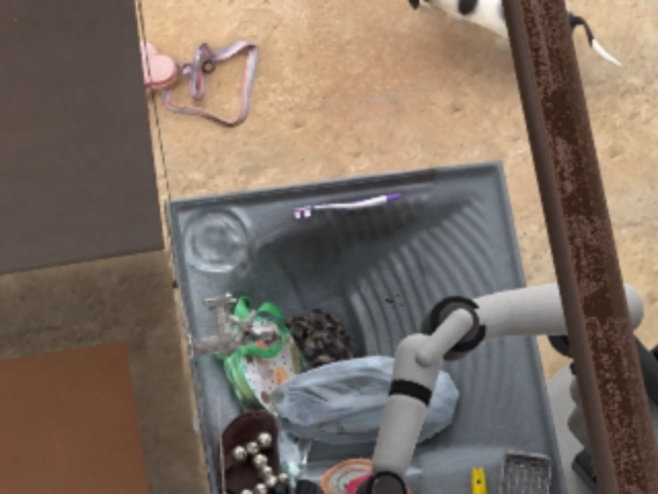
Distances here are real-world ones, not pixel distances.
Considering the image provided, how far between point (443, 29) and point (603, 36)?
0.34 m

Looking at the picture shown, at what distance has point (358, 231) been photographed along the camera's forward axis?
4.51 m

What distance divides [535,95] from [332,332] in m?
1.93

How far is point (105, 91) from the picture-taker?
4.56m

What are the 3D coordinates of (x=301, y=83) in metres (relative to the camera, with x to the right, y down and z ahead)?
(-0.059, -0.348, 5.637)

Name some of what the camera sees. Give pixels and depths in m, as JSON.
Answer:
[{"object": "pink purse", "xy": [157, 64], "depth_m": 5.606}, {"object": "knotted translucent bag", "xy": [297, 443], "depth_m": 4.440}]

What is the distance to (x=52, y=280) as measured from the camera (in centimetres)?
548.8

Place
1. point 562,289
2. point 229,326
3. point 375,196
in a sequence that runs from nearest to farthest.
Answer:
point 562,289
point 229,326
point 375,196

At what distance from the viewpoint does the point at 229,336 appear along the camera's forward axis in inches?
164.69

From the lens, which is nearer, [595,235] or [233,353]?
[595,235]

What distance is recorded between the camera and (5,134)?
4.68 metres

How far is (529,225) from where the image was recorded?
554.7 centimetres

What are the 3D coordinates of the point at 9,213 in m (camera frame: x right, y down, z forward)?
(-0.619, -0.066, 5.112)

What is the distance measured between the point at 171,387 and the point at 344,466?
3.712 feet

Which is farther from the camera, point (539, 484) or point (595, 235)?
point (539, 484)

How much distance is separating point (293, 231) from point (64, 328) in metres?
1.10

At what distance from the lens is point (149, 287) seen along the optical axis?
18.005 feet

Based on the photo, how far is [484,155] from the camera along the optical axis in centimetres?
559.4
